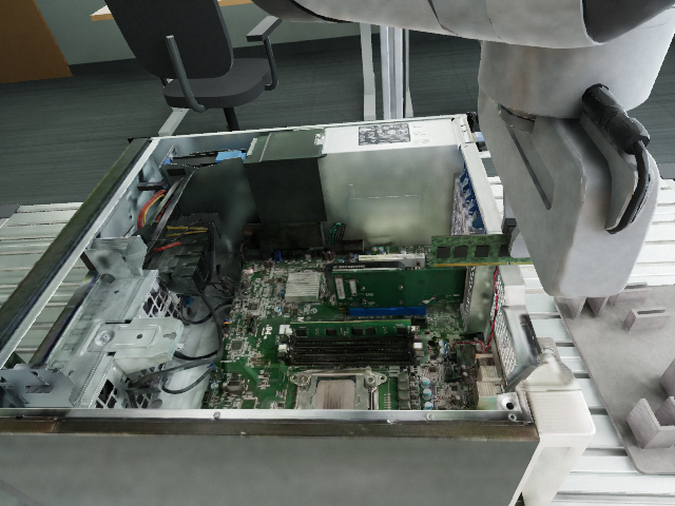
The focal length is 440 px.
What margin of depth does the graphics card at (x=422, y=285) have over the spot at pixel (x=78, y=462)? 16.2 cm farther.
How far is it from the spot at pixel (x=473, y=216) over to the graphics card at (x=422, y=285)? My estimate is 9.3 cm.
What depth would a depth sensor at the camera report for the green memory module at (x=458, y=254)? It's about 33.6 cm away.
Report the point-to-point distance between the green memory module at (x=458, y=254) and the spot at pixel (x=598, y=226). Just about 14.6 cm.
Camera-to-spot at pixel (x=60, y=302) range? Somewhere near 63.3 cm.
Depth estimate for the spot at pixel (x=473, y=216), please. The spot at pixel (x=473, y=216) sits about 45.2 cm away.
